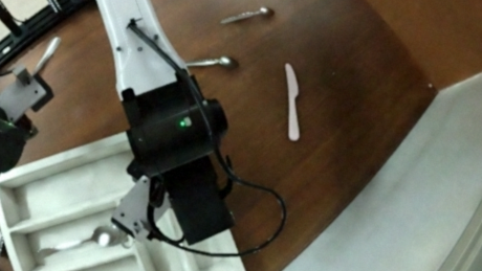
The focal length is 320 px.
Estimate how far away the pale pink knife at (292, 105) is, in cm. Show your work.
Real size ≈ 17.1 cm
Edges: (291, 65), (294, 141)
Apparent size = √((294 - 291)² + (141 - 65)²) = 76 px
Depth = focal length × real size / apparent size = 320 × 17.1 / 76 = 72.0 cm
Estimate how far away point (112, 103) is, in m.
0.633
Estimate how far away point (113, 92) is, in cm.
63.8
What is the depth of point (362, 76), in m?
0.726
